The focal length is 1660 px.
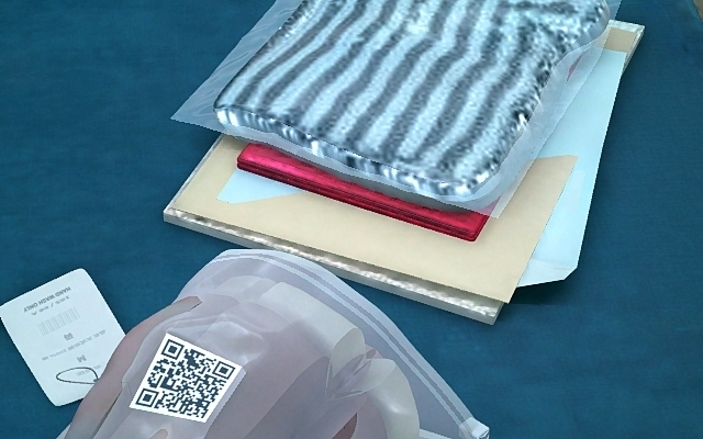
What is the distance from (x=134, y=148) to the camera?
1061 millimetres

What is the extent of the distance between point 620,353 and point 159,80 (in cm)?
36.9

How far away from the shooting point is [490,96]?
3.416 ft

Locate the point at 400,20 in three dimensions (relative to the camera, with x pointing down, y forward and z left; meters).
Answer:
(-0.132, 1.097, -0.032)

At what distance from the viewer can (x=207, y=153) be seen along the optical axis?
1.049 m

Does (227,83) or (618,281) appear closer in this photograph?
(618,281)

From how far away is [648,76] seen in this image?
1142mm

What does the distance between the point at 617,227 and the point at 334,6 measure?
9.82 inches

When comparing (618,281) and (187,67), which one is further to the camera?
(187,67)

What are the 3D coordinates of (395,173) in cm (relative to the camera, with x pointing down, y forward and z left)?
(-2.7, 99.3, -2.7)

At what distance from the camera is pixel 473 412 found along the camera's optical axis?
912mm

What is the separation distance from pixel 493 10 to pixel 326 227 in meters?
0.208

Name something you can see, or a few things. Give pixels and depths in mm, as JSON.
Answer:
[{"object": "cream spiral notebook", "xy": [305, 222], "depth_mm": 998}, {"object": "red certificate book", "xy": [293, 167], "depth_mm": 1023}]

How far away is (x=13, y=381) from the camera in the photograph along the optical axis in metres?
0.913

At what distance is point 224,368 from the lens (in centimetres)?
69.6

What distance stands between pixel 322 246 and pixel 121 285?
0.394ft

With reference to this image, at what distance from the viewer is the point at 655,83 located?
1136 mm

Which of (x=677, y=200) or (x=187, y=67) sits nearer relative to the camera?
(x=677, y=200)
